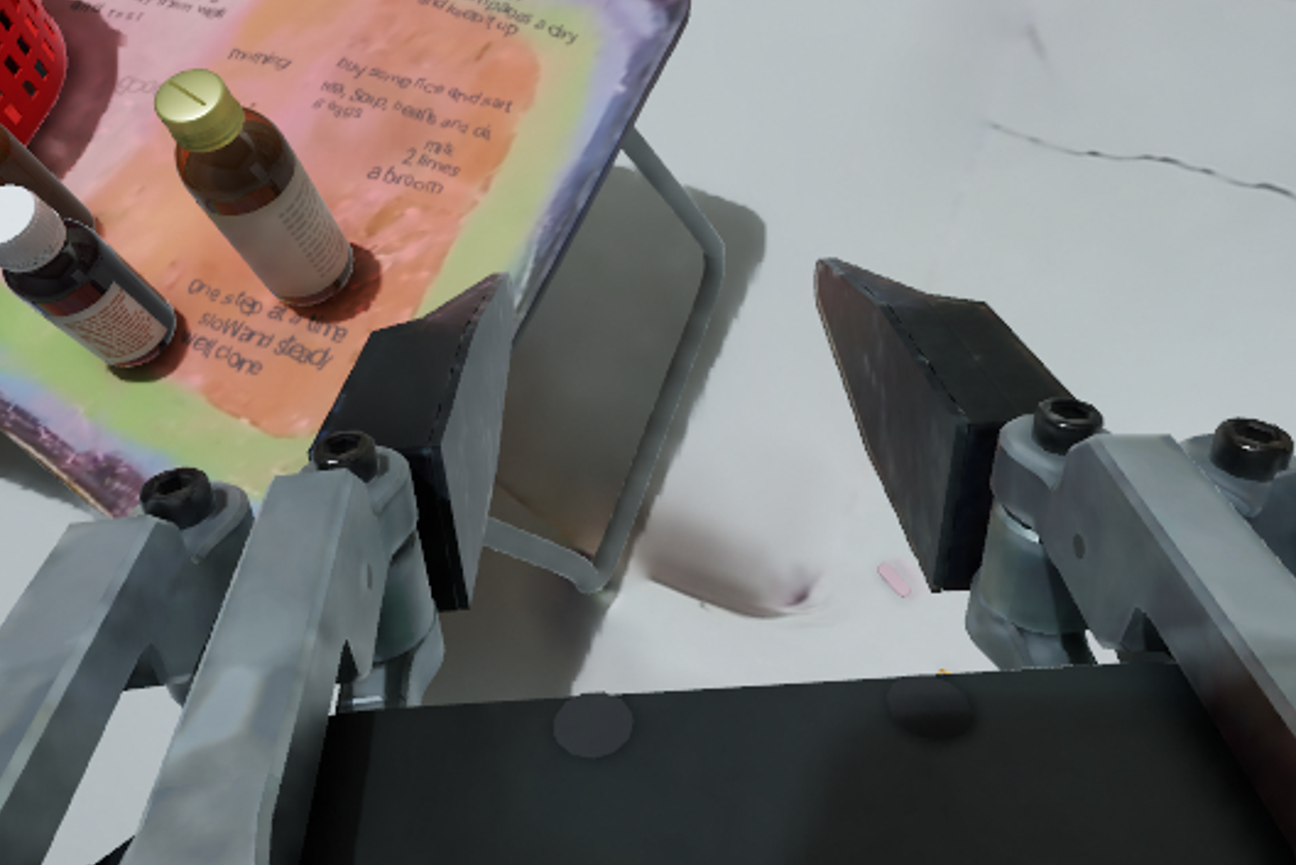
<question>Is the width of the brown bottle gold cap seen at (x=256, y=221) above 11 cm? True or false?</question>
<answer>false</answer>
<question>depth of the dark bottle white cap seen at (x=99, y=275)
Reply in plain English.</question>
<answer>I'd say 40.4 cm.</answer>
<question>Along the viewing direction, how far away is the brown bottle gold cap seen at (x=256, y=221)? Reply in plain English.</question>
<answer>Roughly 39.7 cm from the viewpoint.</answer>
